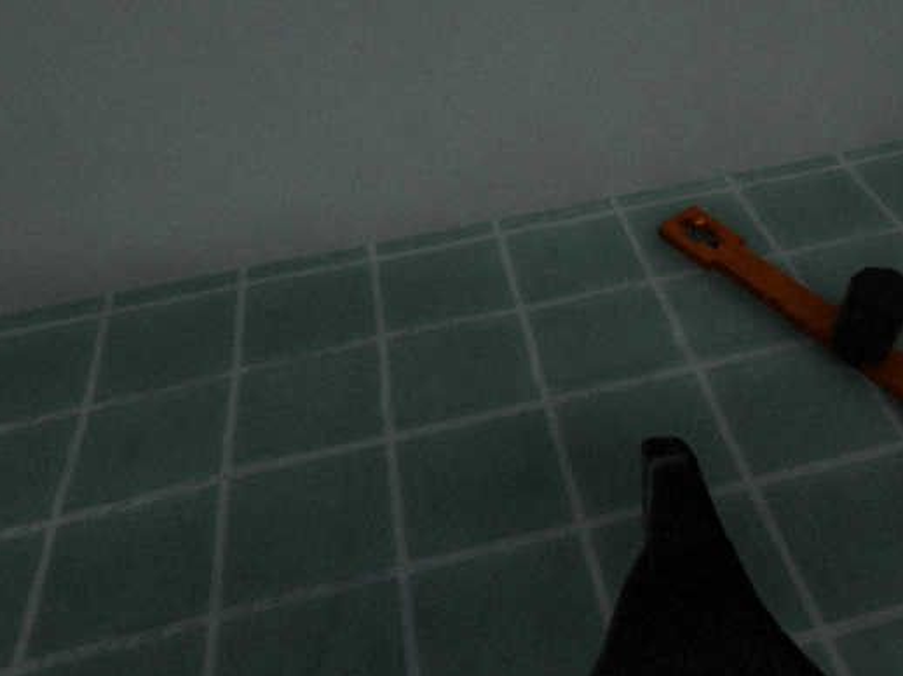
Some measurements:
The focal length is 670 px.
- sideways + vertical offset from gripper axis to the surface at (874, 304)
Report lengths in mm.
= right 46 and up 7
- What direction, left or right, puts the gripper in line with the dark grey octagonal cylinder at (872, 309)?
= right
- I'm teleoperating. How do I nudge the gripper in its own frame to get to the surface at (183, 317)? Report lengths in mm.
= left 167, down 14 and forward 122
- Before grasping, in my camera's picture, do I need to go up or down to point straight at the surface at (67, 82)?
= up
